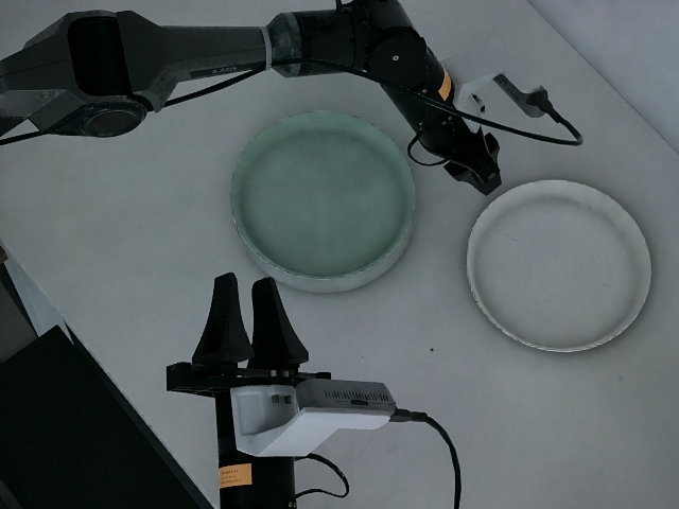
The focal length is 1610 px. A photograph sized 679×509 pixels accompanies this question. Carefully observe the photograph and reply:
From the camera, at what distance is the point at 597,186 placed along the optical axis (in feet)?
5.430

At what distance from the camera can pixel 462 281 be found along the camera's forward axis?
5.290 ft

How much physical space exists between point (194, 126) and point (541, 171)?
1.192 ft

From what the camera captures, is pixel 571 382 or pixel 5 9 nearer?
pixel 571 382

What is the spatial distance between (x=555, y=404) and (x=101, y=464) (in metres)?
0.448

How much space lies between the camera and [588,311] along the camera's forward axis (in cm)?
159.8

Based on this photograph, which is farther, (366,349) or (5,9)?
(5,9)

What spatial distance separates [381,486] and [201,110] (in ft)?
1.447

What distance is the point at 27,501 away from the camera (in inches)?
61.26

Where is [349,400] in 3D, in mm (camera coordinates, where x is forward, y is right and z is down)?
(1173, 7, 107)

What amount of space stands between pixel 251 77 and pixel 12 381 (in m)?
0.402

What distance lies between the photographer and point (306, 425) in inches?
45.66

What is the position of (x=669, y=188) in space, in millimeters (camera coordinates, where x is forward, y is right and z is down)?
(1656, 341, -68)

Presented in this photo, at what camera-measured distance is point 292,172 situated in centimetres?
162.5

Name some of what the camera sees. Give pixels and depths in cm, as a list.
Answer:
- white round dish [552, 286]: 160.7 cm
- green round dish [349, 212]: 160.9 cm

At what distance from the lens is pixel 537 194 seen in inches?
64.64

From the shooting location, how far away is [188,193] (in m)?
1.644
